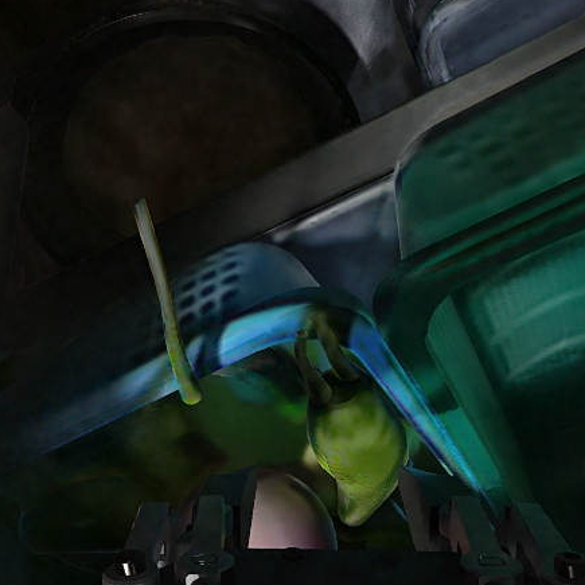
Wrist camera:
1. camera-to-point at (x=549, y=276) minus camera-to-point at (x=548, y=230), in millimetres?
164 millimeters
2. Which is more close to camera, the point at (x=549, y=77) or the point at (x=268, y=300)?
the point at (x=268, y=300)
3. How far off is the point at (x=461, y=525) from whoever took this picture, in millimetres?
137 millimeters
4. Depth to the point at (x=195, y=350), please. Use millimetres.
225 millimeters
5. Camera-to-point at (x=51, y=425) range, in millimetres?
238 millimeters
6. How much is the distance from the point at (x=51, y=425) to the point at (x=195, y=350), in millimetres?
63 millimeters
